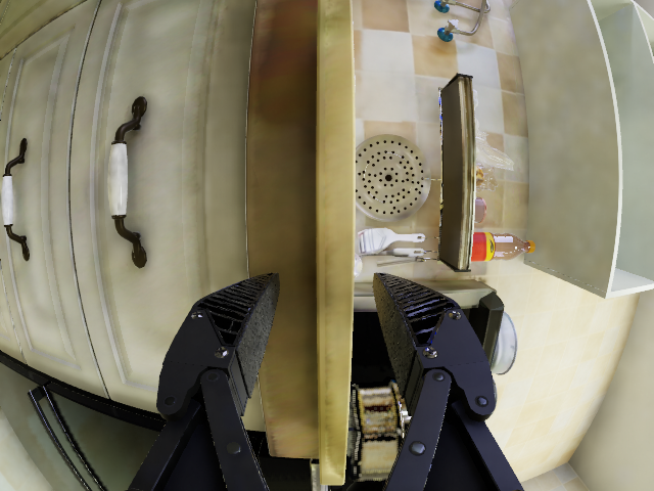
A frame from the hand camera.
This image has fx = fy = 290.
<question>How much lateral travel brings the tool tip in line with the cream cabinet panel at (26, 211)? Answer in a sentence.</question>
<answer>For the fingers to line up with the cream cabinet panel at (26, 211), the hand should shift 36.3 cm left.</answer>
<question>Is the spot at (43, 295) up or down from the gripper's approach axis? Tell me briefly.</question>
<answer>Shift down.</answer>
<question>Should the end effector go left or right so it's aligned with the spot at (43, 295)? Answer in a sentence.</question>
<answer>Aligning the TCP with the spot at (43, 295) requires a shift to the left.</answer>
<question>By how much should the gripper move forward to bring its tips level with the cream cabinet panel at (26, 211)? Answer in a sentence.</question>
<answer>Along the gripper's pointing direction, the cream cabinet panel at (26, 211) lies ahead of the fingertips by 7.3 cm.</answer>
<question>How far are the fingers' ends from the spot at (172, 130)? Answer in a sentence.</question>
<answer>From the fingertips, the distance to the spot at (172, 130) comes to 17.5 cm.</answer>
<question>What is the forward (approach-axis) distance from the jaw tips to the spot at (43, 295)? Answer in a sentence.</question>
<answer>Only counting the approach direction, the spot at (43, 295) is forward of the fingertip plane by 4.8 cm.</answer>
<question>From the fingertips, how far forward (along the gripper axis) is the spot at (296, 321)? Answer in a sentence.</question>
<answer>For the fingertips to be even with the spot at (296, 321), the arm must advance 2.1 cm.</answer>
